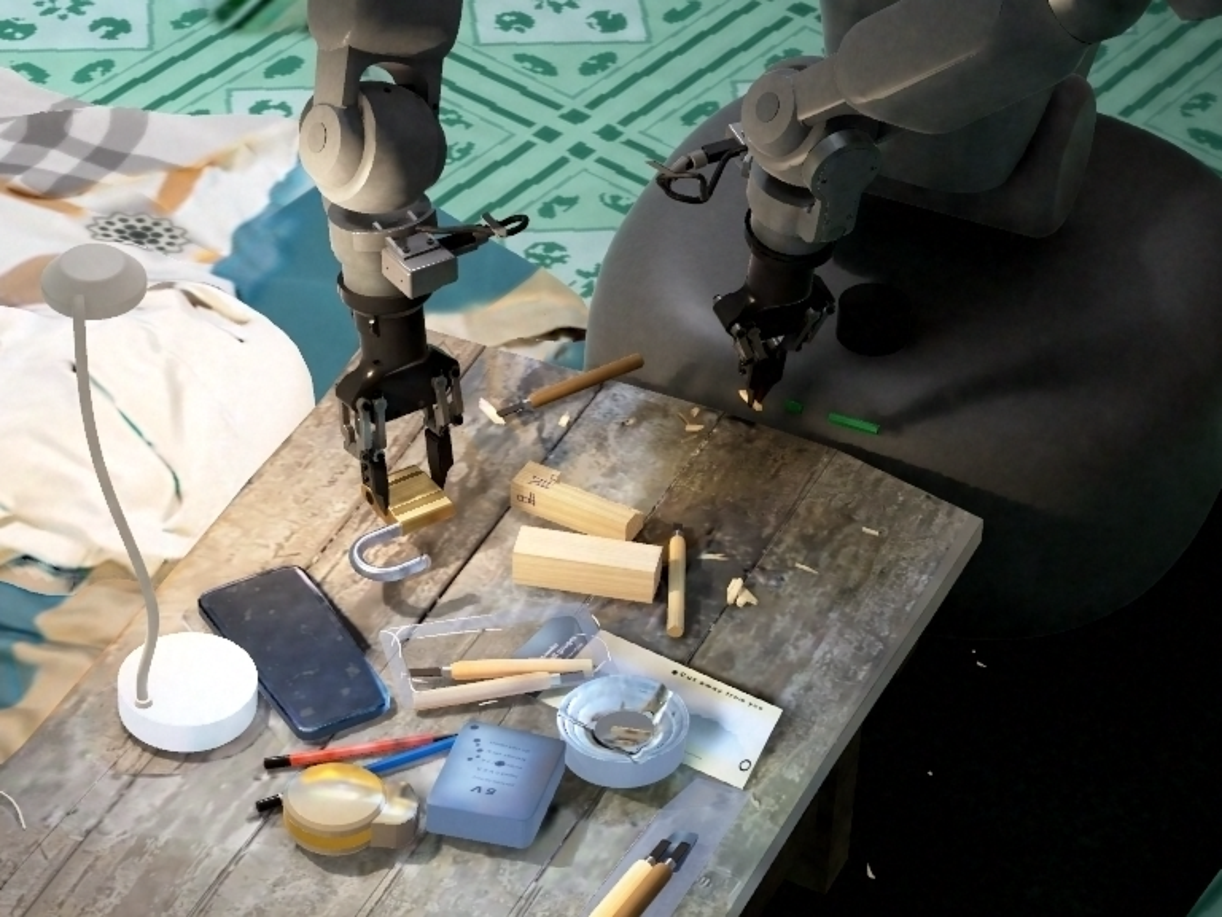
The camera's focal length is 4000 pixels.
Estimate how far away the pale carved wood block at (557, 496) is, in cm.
305.0
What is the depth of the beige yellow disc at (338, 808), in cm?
279.4
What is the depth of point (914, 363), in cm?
325.2
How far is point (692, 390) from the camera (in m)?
3.276
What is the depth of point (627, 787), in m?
2.836
